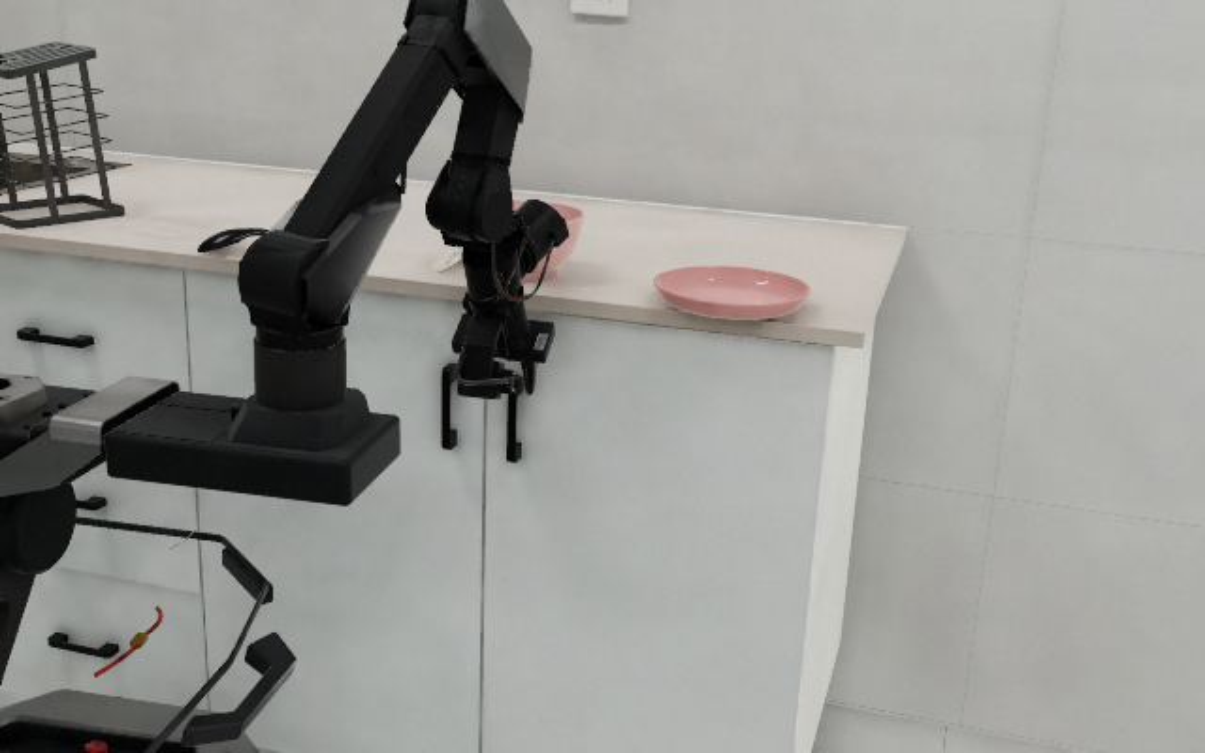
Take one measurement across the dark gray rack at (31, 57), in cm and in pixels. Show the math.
Physical span ≈ 23.5 cm
Opposite edges: (40, 45), (63, 223)
Span in the image = √((63 - 40)² + (223 - 45)²) = 179 px
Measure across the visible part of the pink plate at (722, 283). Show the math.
Physical span ≈ 17.1 cm
Opposite edges: (657, 292), (811, 292)
Span in the image = 811 - 657 = 154 px
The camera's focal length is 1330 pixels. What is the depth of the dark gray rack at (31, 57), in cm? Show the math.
Depth = focal length · physical span / span in the image = 1330 · 23.5 / 179 = 174.6 cm
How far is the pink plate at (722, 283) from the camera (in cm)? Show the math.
Depth = focal length · physical span / span in the image = 1330 · 17.1 / 154 = 147.7 cm
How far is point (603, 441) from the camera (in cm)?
151.8
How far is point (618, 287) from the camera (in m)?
1.52
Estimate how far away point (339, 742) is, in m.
1.76
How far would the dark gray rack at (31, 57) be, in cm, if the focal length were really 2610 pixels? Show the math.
Depth = focal length · physical span / span in the image = 2610 · 23.5 / 179 = 342.7 cm
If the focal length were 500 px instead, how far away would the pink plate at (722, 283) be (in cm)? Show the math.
Depth = focal length · physical span / span in the image = 500 · 17.1 / 154 = 55.5 cm
